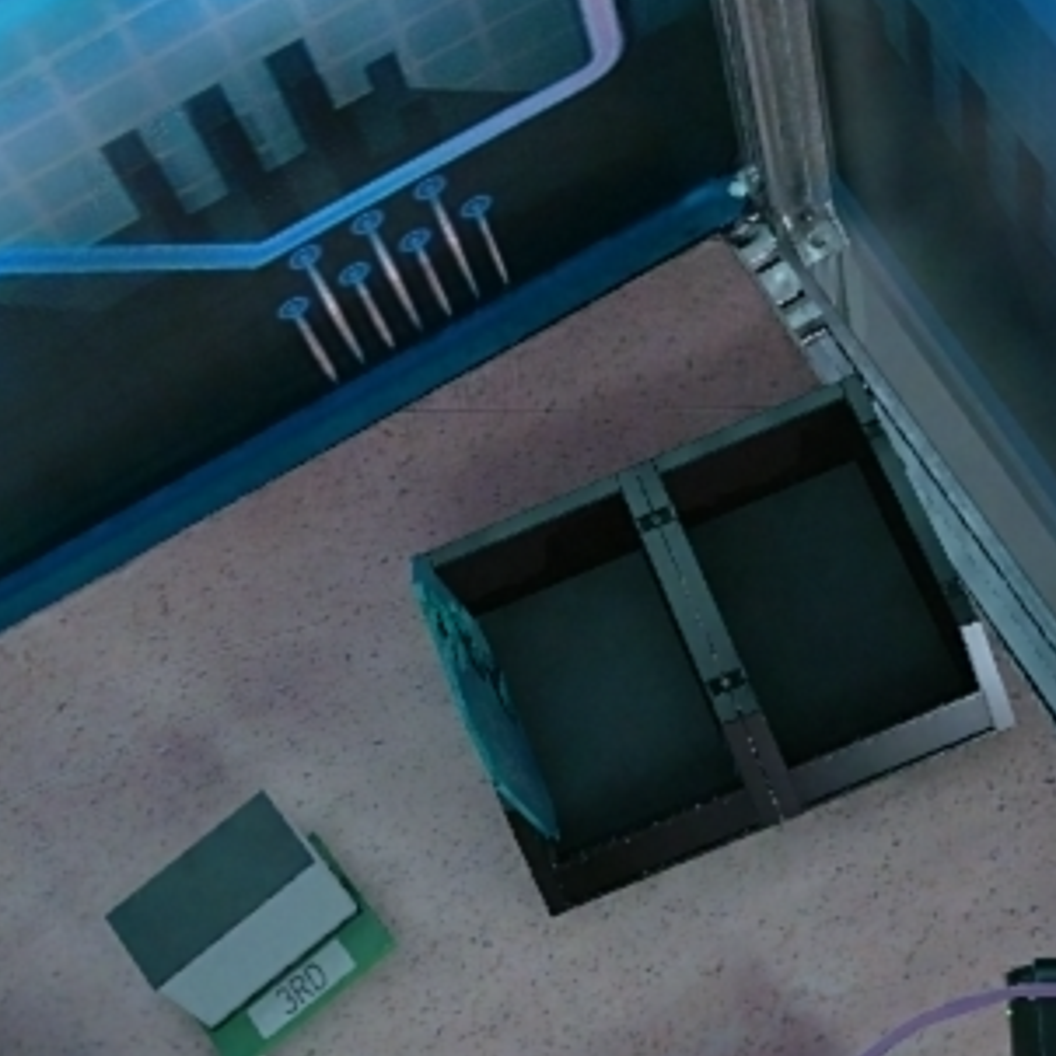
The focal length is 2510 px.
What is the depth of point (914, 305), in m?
1.399
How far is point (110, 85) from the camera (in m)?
1.116
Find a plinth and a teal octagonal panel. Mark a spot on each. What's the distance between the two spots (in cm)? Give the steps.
Plinth: at (291, 998), depth: about 123.0 cm
Teal octagonal panel: at (522, 781), depth: about 119.2 cm
Difference in the image plane: about 16.0 cm
Depth difference = 123.0 - 119.2 = 3.8 cm
Total distance = sqrt(difference in the image plane^2 + depth difference^2) = sqrt(16.0^2 + 3.8^2) = 16.4 cm
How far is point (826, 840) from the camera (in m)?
1.225
